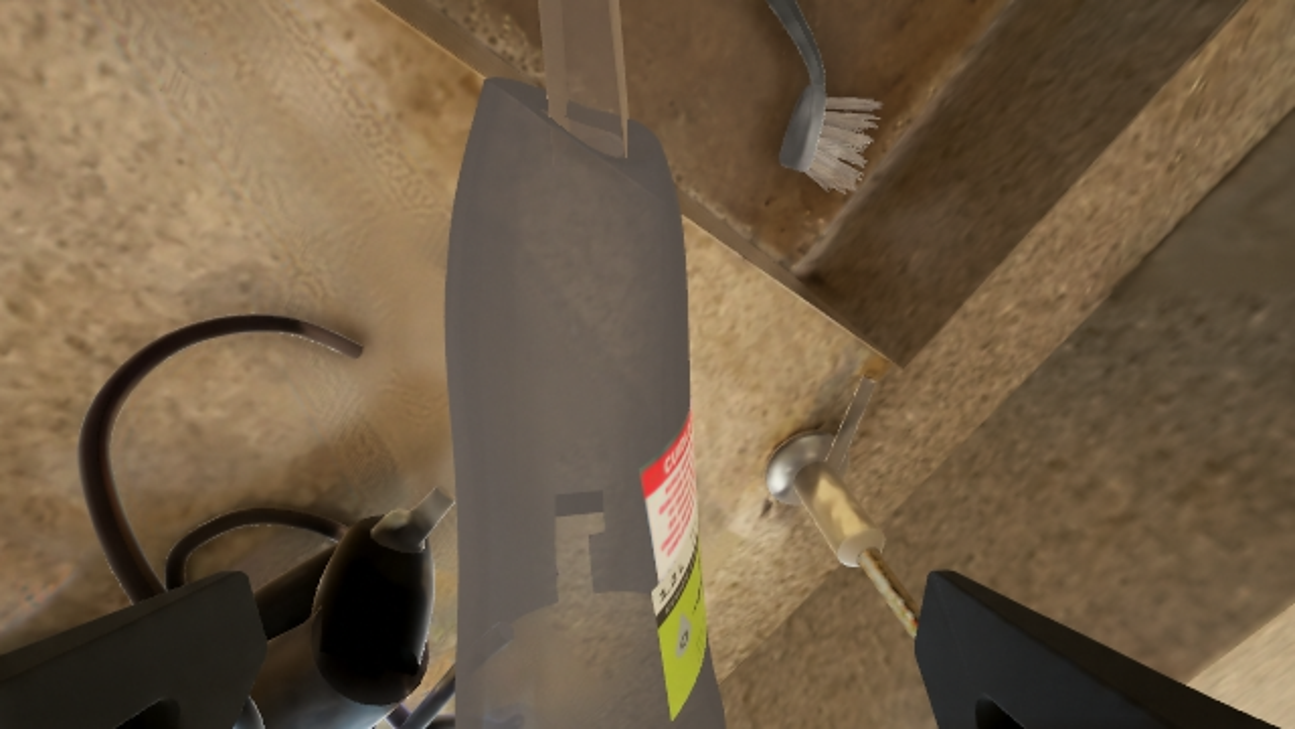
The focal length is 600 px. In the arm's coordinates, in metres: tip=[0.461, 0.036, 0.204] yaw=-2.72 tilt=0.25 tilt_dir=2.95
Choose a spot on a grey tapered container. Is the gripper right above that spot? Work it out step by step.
Grey tapered container: pixel (563, 414)
Where the gripper would land: (545, 305)
Error right in the image ≈ 0.002 m
Error up in the image ≈ -0.030 m
Image right, in the arm's axes = (cos(yaw), sin(yaw)) = (cos(-2.72), sin(-2.72)) = (-0.912, -0.409)
Image up, in the arm's axes = (-sin(yaw), cos(yaw)) = (0.409, -0.912)
Move = error right · image right + error up · image up = 0.002 · (-0.912, -0.409) + (-0.030) · (0.409, -0.912) = (-0.014, 0.027) m
Target = tip + move = (0.461, 0.036) + (-0.014, 0.027) = (0.447, 0.063) m
Length of the move = √((-0.014)² + 0.027²) = 0.030 m
Lined up (within 0.02 m)? 0.030 ≥ 0.02, so no
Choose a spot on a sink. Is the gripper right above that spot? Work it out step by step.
Sink: pixel (1016, 169)
Where the gripper would land: (545, 305)
Error right in the image ≈ 0.249 m
Error up in the image ≈ 0.006 m
Image right, in the arm's axes = (cos(yaw), sin(yaw)) = (cos(-2.72), sin(-2.72)) = (-0.912, -0.409)
Image up, in the arm's axes = (-sin(yaw), cos(yaw)) = (0.409, -0.912)
Move = error right · image right + error up · image up = 0.249 · (-0.912, -0.409) + 0.006 · (0.409, -0.912) = (-0.225, -0.107) m
Target = tip + move = (0.461, 0.036) + (-0.225, -0.107) = (0.236, -0.071) m
Length of the move = √((-0.225)² + (-0.107)²) = 0.249 m
Lined up (within 0.02 m)? 0.249 ≥ 0.02, so no
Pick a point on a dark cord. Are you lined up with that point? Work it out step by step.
Dark cord: pixel (110, 395)
Where the gripper would land: (545, 305)
Error right in the image ≈ -0.116 m
Error up in the image ≈ -0.017 m
Image right, in the arm's axes = (cos(yaw), sin(yaw)) = (cos(-2.72), sin(-2.72)) = (-0.912, -0.409)
Image up, in the arm's axes = (-sin(yaw), cos(yaw)) = (0.409, -0.912)
Move = error right · image right + error up · image up = -0.116 · (-0.912, -0.409) + (-0.017) · (0.409, -0.912) = (0.099, 0.063) m
Target = tip + move = (0.461, 0.036) + (0.099, 0.063) = (0.560, 0.099) m
Length of the move = √(0.099² + 0.063²) = 0.117 m
Lined up (within 0.02 m)? 0.117 ≥ 0.02, so no
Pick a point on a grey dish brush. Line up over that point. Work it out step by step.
Grey dish brush: pixel (832, 132)
Where the gripper would land: (545, 305)
Error right in the image ≈ 0.177 m
Error up in the image ≈ 0.017 m
Image right, in the arm's axes = (cos(yaw), sin(yaw)) = (cos(-2.72), sin(-2.72)) = (-0.912, -0.409)
Image up, in the arm's axes = (-sin(yaw), cos(yaw)) = (0.409, -0.912)
Move = error right · image right + error up · image up = 0.177 · (-0.912, -0.409) + 0.017 · (0.409, -0.912) = (-0.154, -0.088) m
Target = tip + move = (0.461, 0.036) + (-0.154, -0.088) = (0.307, -0.052) m
Length of the move = √((-0.154)² + (-0.088)²) = 0.177 m
Already lined up (within 0.02 m)? 0.177 ≥ 0.02, so no
